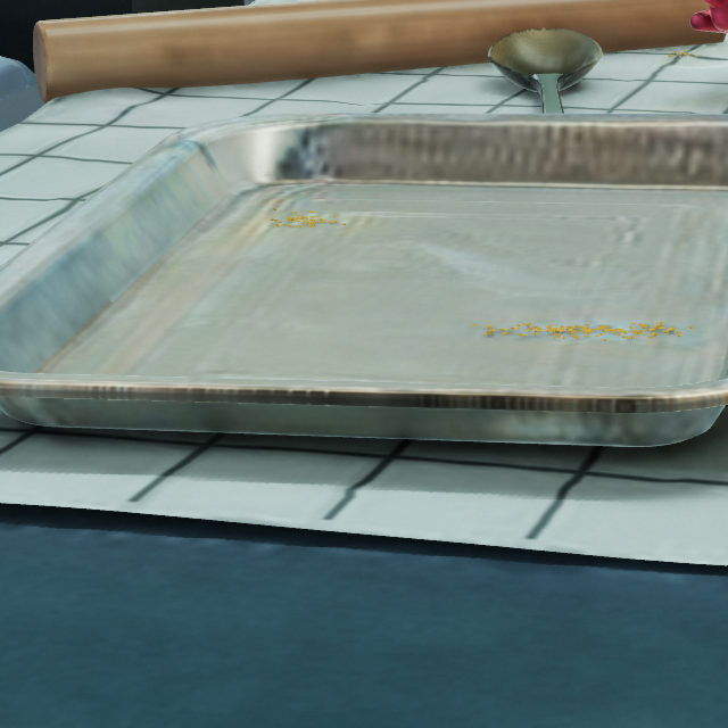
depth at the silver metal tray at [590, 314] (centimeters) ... 59.3
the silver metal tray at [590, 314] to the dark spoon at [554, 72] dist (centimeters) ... 27.9
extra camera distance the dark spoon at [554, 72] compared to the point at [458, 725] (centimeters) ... 46.2
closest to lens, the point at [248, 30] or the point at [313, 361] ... point at [313, 361]
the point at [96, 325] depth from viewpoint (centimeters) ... 59.7
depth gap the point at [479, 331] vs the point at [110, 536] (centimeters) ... 10.6
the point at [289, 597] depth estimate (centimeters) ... 44.7
